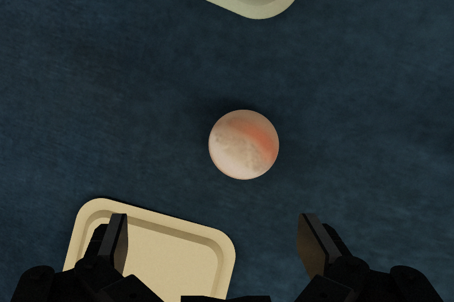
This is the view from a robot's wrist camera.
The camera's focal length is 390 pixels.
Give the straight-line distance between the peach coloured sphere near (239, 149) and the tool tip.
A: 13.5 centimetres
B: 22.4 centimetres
A
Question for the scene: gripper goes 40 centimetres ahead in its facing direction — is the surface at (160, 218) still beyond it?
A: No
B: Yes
A
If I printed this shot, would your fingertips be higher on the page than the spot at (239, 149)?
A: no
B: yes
A
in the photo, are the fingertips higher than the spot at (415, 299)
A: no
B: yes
B
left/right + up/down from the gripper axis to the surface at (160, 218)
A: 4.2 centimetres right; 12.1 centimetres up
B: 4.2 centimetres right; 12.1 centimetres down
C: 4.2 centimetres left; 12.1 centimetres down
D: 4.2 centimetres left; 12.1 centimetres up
C
